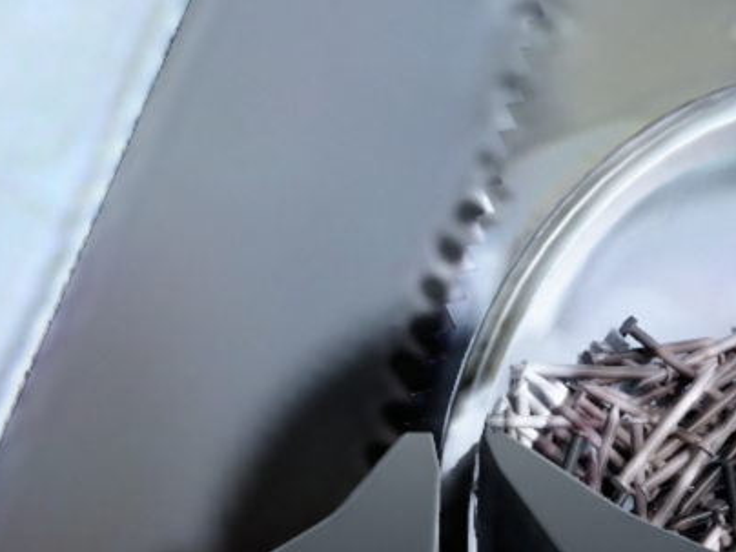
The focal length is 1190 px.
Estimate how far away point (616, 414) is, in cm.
14.0
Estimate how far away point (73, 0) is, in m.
0.178
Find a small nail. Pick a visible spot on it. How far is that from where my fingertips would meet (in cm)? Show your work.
Where the fingertips would meet: pixel (454, 490), depth ~ 11.8 cm
Small nail: pixel (691, 396), depth ~ 14.1 cm
Forward = object depth - fingertip depth = 14.1 - 11.8 = 2.3 cm
Right of the fingertips ~ 2.9 cm
Down from the fingertips ~ -0.7 cm
Total distance = sqrt(forward**2 + right**2 + down**2) = sqrt(2.3**2 + 2.9**2 + (-0.7)**2) = 3.8 cm
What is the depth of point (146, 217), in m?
0.174
